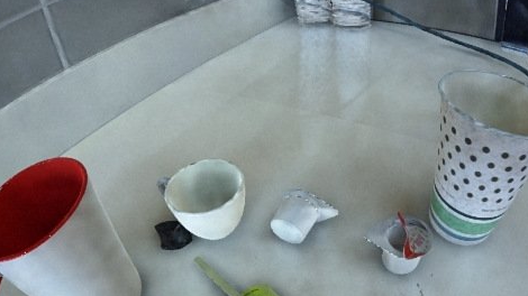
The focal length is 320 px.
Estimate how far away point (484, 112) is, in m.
0.203
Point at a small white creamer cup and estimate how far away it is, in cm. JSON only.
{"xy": [290, 222], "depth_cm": 22.7}
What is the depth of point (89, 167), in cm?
37.8
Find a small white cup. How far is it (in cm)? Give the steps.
Position in the image: (203, 204)
Edges: (192, 163), (226, 236)
Span in pixels = √((226 − 192)² + (236 − 163)²) = 81 px
Physical span ≈ 6.6 cm
Distance from the camera = focal length × physical span ÷ span in pixels = 320 × 6.6 ÷ 81 = 26.1 cm
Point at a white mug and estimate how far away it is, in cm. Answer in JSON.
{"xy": [54, 259], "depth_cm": 14.3}
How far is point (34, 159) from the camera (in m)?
0.385
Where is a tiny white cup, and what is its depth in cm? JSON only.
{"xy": [396, 240], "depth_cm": 22.0}
